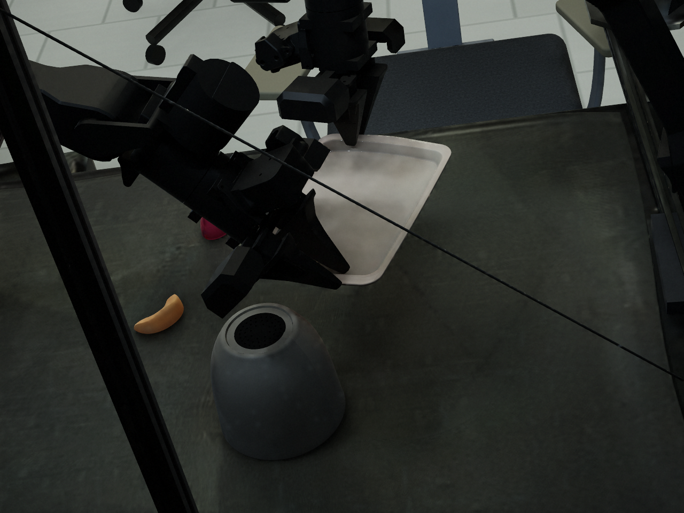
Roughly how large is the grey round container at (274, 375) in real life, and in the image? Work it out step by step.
Physical span ≈ 14.7 cm
Opposite edges: (247, 306), (297, 456)
Span in pixels = √((297 - 247)² + (456 - 306)²) = 158 px
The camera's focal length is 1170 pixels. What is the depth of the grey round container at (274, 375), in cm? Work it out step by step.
Distance from the camera = focal length · physical span / span in pixels = 1170 · 14.7 / 158 = 108.9 cm
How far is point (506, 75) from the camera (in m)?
2.146
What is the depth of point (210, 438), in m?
1.139
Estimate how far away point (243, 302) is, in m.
1.286
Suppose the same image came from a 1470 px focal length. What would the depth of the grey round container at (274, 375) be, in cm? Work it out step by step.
Distance from the camera = focal length · physical span / span in pixels = 1470 · 14.7 / 158 = 136.8 cm
